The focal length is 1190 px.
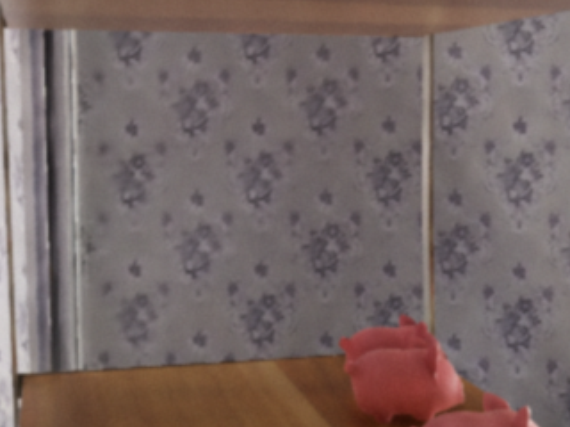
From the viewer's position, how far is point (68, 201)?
107.5 centimetres

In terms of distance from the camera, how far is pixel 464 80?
1.035m

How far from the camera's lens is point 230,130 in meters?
1.081

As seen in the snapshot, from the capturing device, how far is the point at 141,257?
1.108 m

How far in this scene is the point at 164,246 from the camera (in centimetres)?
110.2

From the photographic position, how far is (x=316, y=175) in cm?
106.9

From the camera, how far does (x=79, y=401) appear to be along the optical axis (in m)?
0.524

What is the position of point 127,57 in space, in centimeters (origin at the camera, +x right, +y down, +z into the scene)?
(-14.1, -14.1, 109.5)

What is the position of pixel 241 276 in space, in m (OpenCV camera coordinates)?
(-0.039, 0.057, 1.090)

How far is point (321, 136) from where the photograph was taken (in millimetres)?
1065

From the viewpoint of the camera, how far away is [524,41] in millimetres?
1021

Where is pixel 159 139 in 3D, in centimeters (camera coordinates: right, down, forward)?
(-11.3, -6.7, 109.5)
